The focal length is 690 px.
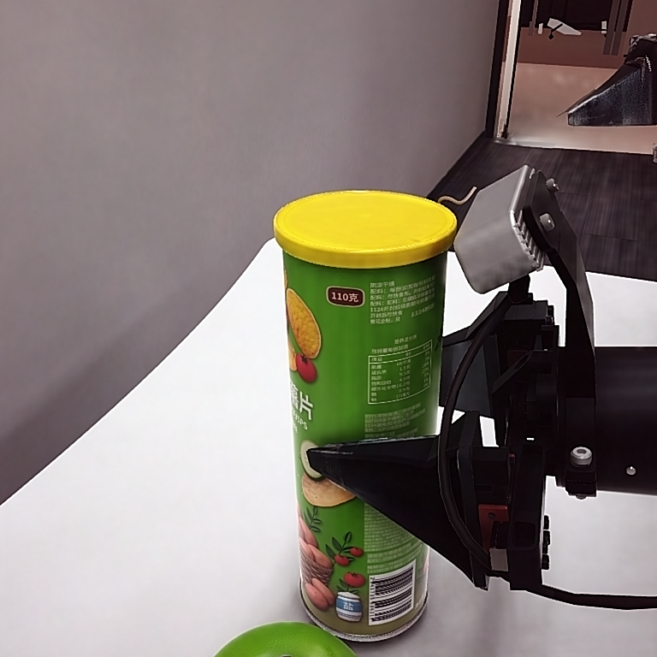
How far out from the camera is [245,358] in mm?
581

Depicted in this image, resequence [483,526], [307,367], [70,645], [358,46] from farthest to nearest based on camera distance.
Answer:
[358,46] → [70,645] → [307,367] → [483,526]

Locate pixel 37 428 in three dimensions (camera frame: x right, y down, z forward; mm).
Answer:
(-394, 135, 934)

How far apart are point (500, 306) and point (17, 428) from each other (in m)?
0.813

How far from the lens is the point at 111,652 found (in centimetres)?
34.5

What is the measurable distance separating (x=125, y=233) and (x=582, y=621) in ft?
2.792

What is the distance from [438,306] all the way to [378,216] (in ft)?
0.141

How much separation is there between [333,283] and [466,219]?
0.054m

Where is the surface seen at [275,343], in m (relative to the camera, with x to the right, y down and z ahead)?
(-0.047, 0.013, 0.602)

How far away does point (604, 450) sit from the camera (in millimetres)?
257

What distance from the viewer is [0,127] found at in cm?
78.5

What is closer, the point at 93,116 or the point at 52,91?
the point at 52,91

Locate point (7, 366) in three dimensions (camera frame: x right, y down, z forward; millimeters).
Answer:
(-401, 48, 863)

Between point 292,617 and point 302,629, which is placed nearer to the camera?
point 302,629

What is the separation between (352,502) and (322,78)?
144.3cm

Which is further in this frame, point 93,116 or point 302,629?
point 93,116

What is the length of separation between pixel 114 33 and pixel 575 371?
34.47 inches

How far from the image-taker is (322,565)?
328 millimetres

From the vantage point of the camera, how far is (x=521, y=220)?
22.6 centimetres

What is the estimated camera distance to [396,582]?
0.327 m

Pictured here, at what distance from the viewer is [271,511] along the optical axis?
0.428 meters

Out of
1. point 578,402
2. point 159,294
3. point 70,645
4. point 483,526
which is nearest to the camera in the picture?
point 483,526

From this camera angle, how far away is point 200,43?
111.6cm
